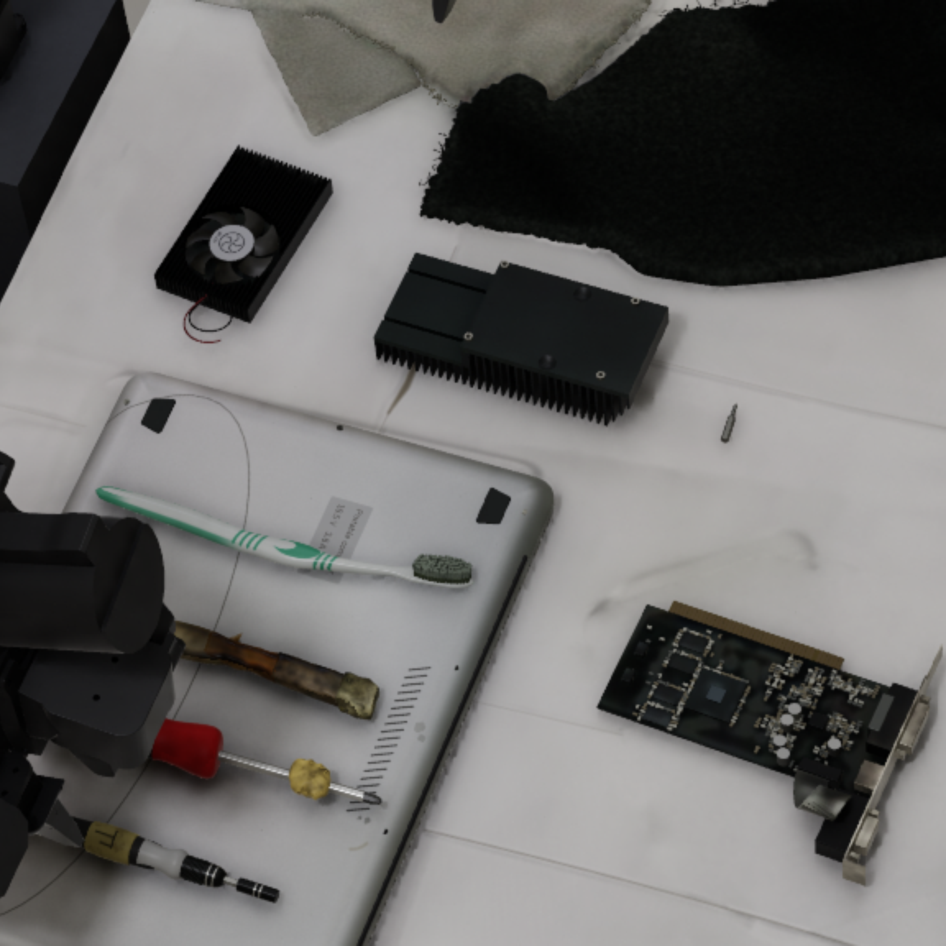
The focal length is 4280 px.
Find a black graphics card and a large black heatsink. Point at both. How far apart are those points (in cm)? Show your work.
Black graphics card: pixel (787, 705), depth ≈ 203.5 cm
Large black heatsink: pixel (585, 358), depth ≈ 212.2 cm
Offset across the image ≈ 19.0 cm
Depth offset = 212.2 - 203.5 = 8.7 cm
Distance = √(offset across the image² + depth offset²) = √(19.0² + 8.7²) = 20.9 cm
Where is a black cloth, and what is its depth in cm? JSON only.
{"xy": [743, 197], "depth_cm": 219.9}
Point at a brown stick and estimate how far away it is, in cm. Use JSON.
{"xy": [288, 667], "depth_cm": 204.5}
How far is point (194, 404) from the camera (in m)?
2.149
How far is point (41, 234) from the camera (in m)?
2.241
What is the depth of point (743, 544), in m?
2.094
